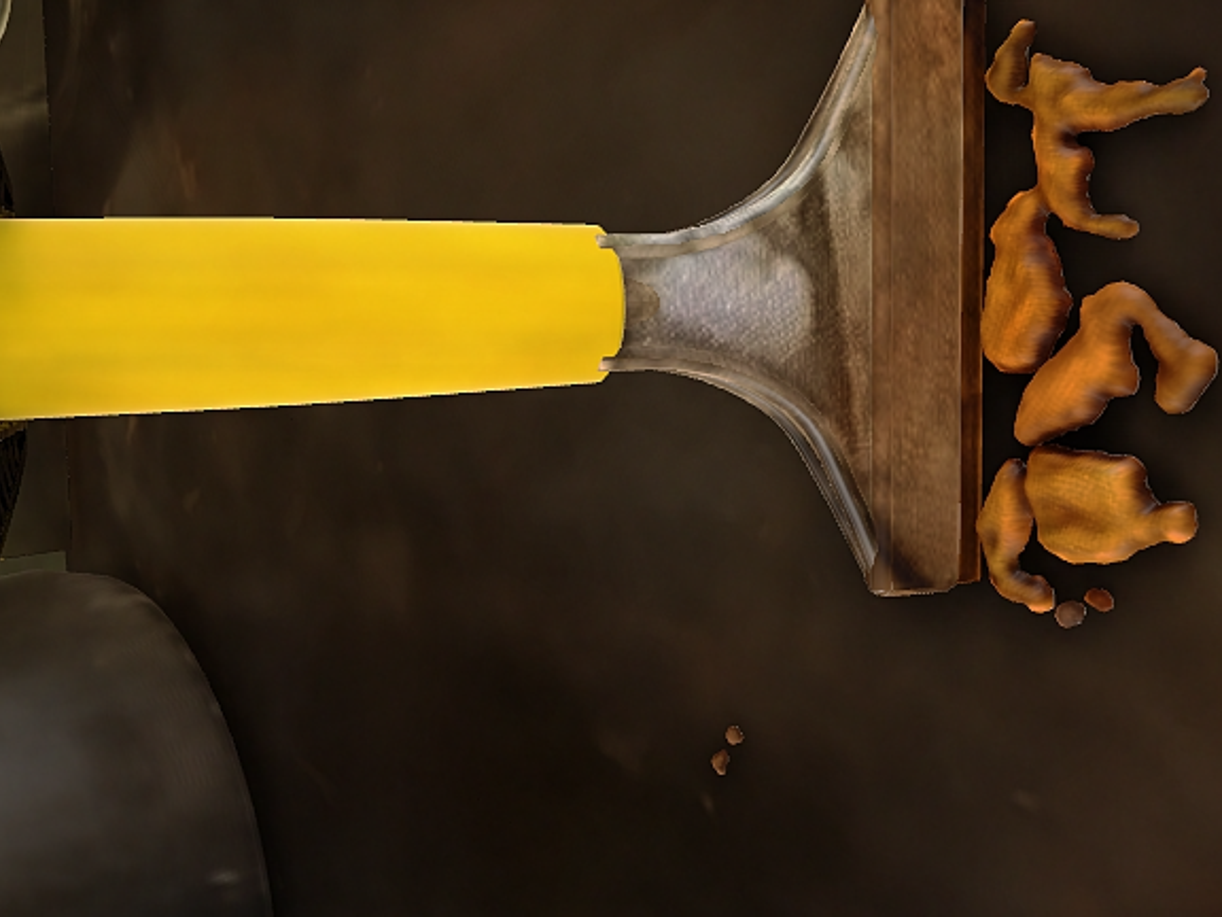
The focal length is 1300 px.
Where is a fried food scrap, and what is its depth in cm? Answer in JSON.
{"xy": [1091, 495], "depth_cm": 20.0}
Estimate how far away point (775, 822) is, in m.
0.26
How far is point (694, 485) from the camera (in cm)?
27.3
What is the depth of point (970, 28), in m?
0.21
